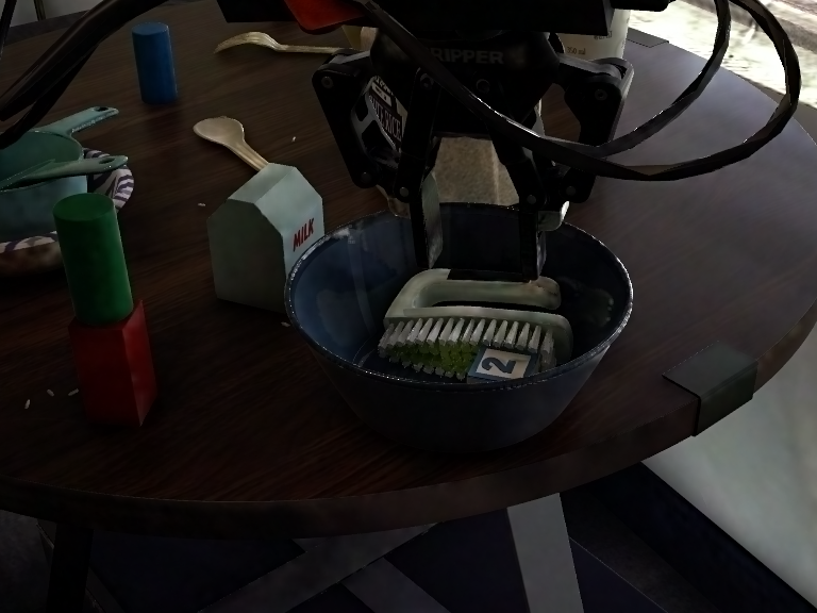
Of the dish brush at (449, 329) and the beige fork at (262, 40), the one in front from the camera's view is the dish brush.
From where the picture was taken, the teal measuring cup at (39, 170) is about 28.4 in away.
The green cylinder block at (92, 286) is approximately 1.1 in in width.
